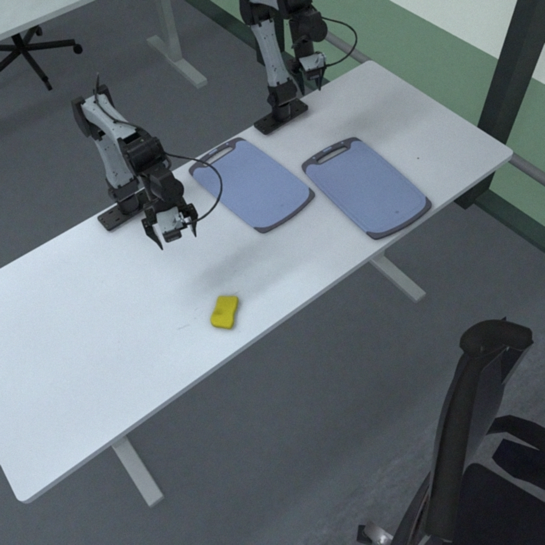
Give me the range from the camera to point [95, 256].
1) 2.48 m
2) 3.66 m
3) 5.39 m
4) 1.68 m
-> 4
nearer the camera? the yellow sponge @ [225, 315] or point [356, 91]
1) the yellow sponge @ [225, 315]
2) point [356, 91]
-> 1
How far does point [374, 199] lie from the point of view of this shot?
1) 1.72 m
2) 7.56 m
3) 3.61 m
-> 1
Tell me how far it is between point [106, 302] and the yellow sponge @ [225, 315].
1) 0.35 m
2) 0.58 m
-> 1
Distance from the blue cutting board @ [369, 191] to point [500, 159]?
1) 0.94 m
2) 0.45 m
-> 2
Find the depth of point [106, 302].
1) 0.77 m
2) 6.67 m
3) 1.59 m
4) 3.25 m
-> 3
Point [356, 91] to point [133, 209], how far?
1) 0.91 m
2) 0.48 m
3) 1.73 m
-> 1
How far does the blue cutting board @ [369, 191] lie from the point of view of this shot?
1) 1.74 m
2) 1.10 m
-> 1
